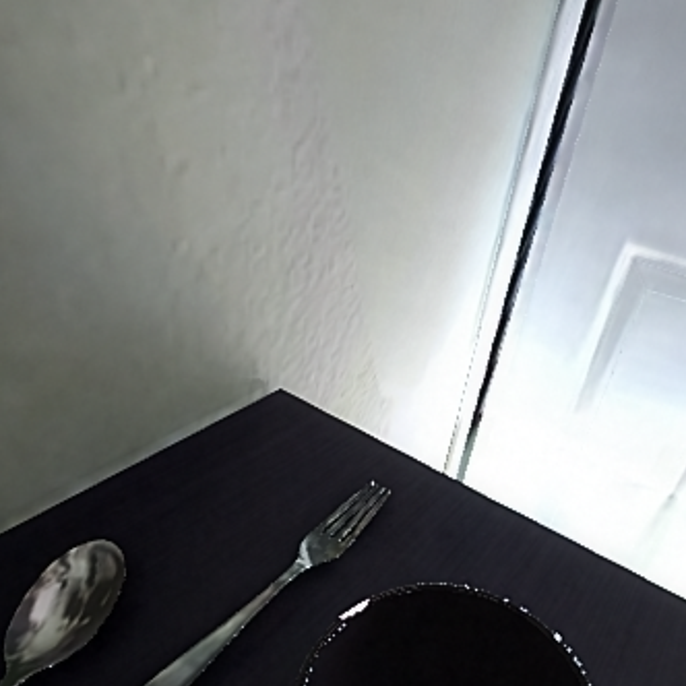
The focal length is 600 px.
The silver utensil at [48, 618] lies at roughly 26.3 centimeters from the camera.
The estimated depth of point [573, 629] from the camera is 26.2 centimeters.
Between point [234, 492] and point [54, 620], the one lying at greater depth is point [234, 492].
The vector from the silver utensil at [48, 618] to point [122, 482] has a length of 8.8 centimeters.
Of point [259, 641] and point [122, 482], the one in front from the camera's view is point [259, 641].
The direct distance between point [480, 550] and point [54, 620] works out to 19.6 centimeters.
